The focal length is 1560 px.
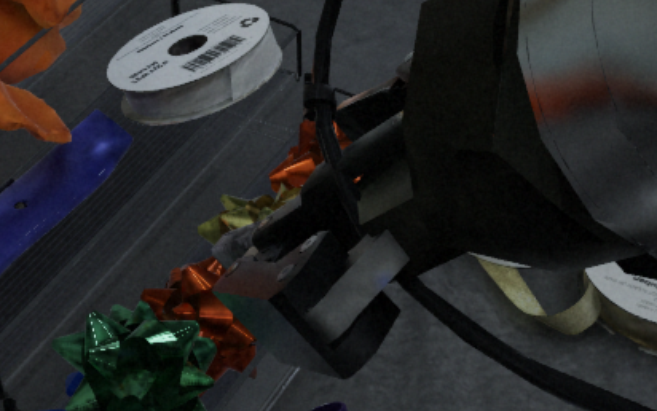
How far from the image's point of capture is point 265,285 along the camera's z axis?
14.22 inches

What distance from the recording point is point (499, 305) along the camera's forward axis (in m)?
0.713

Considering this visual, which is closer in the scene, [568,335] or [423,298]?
[423,298]

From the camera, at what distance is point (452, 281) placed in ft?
2.381

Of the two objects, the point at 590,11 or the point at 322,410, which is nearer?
the point at 590,11

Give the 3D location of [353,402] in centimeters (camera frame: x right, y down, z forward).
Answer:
(1.1, 8.4, 66.5)

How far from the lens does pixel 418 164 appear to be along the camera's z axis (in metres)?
0.343

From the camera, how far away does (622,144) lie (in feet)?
0.896

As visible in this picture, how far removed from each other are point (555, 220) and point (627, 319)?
0.382 m

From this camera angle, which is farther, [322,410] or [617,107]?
[322,410]

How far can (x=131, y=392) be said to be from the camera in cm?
60.3

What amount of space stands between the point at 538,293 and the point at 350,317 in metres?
0.378

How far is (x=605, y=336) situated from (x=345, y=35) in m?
0.269

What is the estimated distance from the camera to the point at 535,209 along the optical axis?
12.67 inches

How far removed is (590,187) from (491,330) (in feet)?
1.371

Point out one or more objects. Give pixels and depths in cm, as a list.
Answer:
- white ribbon spool (220,56): 72.1 cm
- green bow (152,370): 63.5 cm

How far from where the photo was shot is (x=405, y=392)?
2.193 feet

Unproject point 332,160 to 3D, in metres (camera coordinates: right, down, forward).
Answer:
(0.001, -0.011, 0.386)
